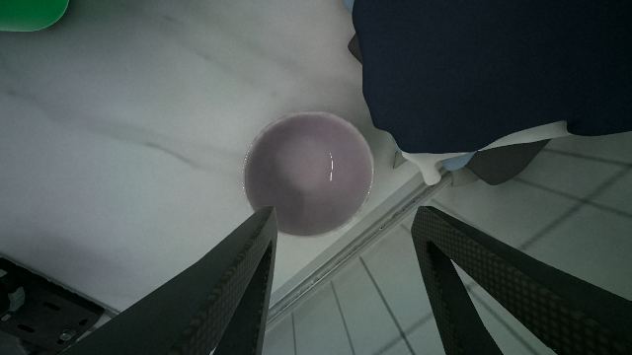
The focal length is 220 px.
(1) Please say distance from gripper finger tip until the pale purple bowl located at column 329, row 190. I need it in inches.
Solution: 6.3 inches
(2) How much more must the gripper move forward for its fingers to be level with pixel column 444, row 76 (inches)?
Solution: 4.1 inches
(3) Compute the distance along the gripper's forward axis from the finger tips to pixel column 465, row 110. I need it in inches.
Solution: 3.9 inches
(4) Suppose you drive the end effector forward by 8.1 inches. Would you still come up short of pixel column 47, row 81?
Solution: no
